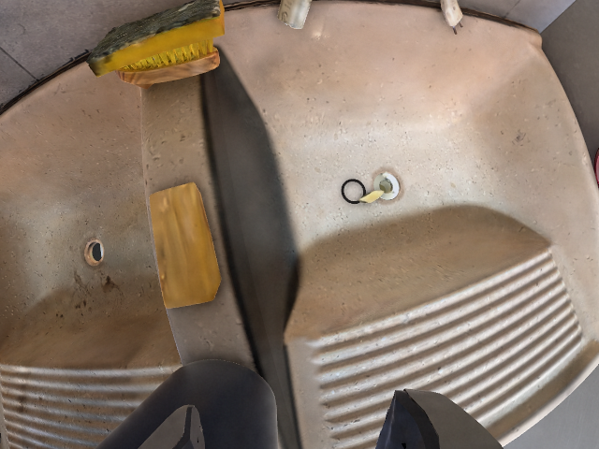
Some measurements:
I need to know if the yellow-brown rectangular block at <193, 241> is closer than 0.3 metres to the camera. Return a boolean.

True

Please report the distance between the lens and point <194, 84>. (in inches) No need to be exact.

10 inches

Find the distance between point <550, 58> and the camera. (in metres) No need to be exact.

0.30 metres

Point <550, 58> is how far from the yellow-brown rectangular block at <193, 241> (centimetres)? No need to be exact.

66 centimetres

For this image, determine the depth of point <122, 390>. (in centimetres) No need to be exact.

28 centimetres

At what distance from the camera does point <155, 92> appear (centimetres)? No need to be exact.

24 centimetres

